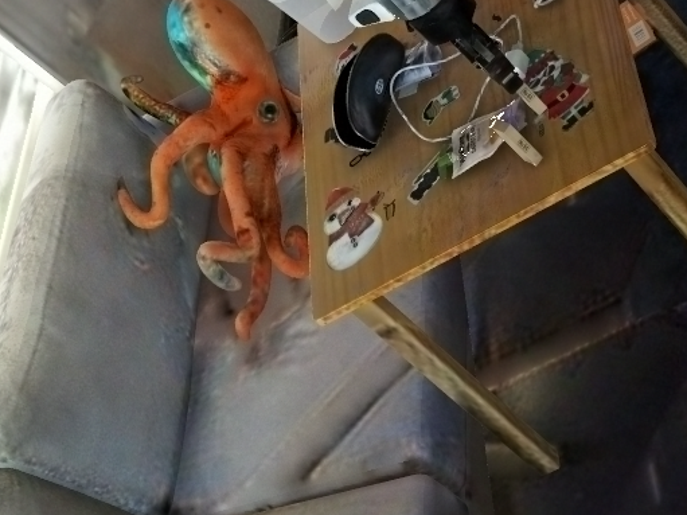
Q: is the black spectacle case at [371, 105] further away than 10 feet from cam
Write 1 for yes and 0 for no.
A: 0
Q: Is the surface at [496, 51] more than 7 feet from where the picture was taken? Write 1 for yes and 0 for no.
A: 0
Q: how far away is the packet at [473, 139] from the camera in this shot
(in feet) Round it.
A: 6
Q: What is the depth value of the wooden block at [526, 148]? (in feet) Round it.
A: 6
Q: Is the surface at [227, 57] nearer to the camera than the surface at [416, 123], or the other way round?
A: surface at [416, 123]
